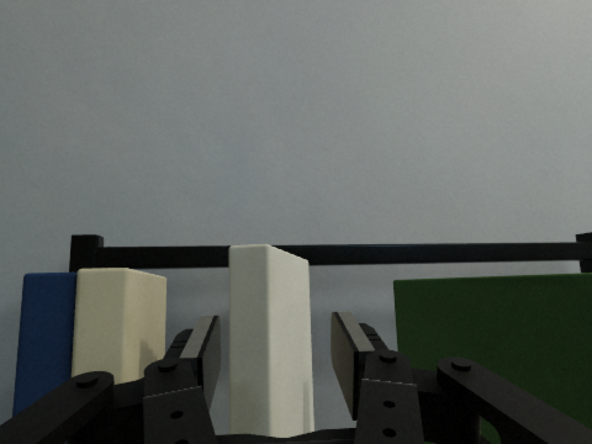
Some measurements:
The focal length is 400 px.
Q: Find which of pixel (64, 174) and the white book @ (279, 305) lies farther from the camera.
Options: the white book @ (279, 305) | pixel (64, 174)
A: pixel (64, 174)
Q: Where along the depth axis is pixel (202, 273), counting from the camera?
Options: 58.4 cm | 18.8 cm | 27.4 cm | 40.0 cm
A: 40.0 cm
Q: Could you work out the distance between pixel (545, 180) and the white book @ (279, 305)?
Options: 91.4 cm | 42.3 cm | 19.6 cm
A: 42.3 cm
Q: Calculate the distance from pixel (586, 204) to pixel (415, 328).
Options: 14.9 cm | 36.6 cm | 23.3 cm | 57.5 cm
A: 36.6 cm
Q: Is pixel (545, 180) further away from the camera than pixel (132, 276)?
Options: Yes | No
A: Yes
